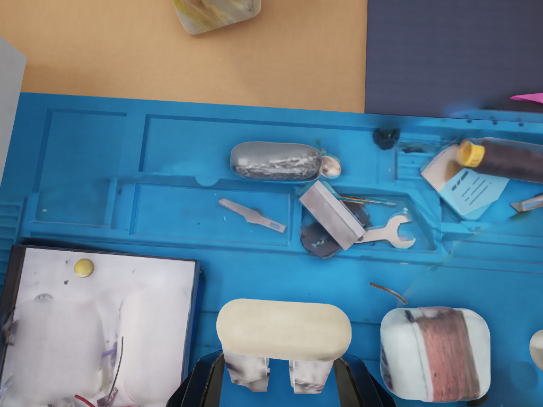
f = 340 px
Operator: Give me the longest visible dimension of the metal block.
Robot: 1.5 inches
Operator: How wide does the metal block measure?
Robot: 0.6 inches
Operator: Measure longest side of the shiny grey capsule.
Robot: 2.0 inches
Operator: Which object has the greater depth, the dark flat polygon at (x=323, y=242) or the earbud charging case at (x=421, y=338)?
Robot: The dark flat polygon
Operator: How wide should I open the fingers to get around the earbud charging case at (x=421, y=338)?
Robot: 2.0 inches
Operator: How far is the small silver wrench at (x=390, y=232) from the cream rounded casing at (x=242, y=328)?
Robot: 4.0 inches
